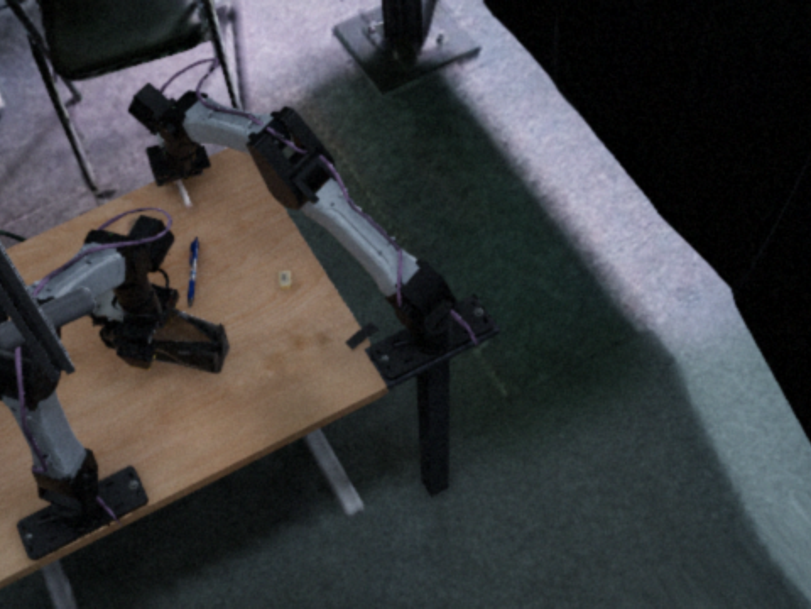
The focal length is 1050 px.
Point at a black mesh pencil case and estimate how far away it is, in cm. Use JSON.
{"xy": [185, 349], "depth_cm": 164.3}
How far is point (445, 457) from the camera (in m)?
2.077
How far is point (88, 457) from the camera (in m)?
1.523
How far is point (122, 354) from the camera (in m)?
1.650
